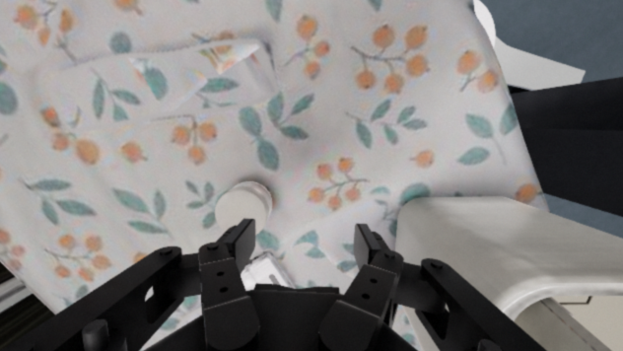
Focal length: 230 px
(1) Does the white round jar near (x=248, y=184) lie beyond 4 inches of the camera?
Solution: Yes.
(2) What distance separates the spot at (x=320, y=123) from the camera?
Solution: 9.5 inches.
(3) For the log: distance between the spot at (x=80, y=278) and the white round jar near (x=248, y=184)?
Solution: 10.4 inches.
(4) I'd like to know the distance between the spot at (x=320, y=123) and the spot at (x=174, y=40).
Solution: 6.6 inches.
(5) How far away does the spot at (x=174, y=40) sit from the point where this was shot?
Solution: 8.9 inches.
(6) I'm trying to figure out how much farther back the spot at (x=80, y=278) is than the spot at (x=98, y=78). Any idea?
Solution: 2.2 inches.
